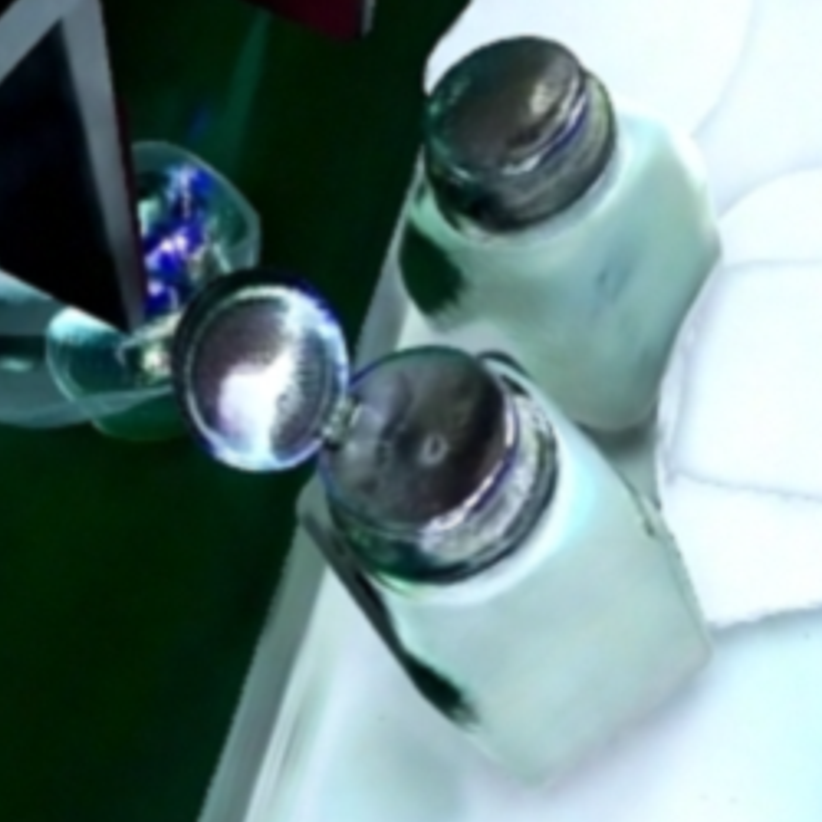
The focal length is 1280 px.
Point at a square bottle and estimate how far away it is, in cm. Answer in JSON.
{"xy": [580, 294], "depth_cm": 29.8}
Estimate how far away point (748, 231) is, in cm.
34.8
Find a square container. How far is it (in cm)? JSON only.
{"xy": [504, 544], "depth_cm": 22.6}
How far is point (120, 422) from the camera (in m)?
0.407
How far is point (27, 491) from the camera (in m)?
0.436
